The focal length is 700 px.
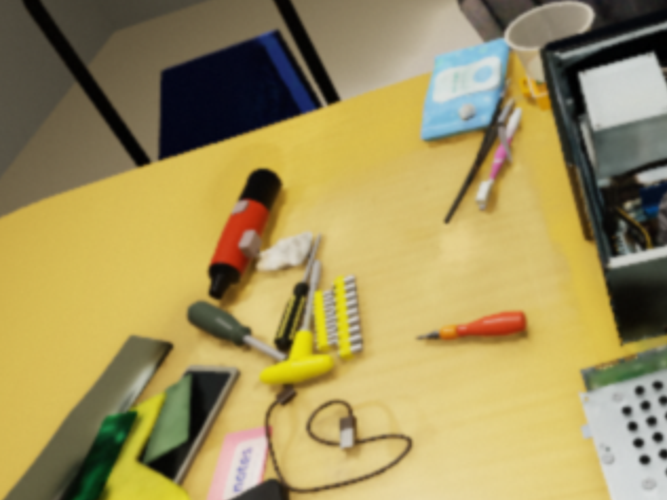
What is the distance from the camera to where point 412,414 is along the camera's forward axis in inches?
23.79

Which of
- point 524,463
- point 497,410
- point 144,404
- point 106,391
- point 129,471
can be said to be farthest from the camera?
point 106,391

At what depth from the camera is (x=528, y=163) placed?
30.87 inches

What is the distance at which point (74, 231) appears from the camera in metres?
1.122

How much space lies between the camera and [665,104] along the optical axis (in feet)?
2.127

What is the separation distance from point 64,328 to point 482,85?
60.9 centimetres

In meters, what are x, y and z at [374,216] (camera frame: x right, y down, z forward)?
(0.051, -0.040, 0.836)

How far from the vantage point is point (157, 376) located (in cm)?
79.2

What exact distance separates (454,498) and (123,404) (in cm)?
38.8

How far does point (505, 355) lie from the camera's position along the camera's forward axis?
0.604 m

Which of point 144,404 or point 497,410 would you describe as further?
point 144,404

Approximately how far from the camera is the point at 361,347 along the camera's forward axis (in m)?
0.678

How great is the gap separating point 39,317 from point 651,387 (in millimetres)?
783

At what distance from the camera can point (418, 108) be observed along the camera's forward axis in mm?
974

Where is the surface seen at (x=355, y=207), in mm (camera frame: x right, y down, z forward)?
(30, -52, 865)

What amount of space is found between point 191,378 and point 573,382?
15.41 inches

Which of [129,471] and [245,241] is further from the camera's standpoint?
[245,241]
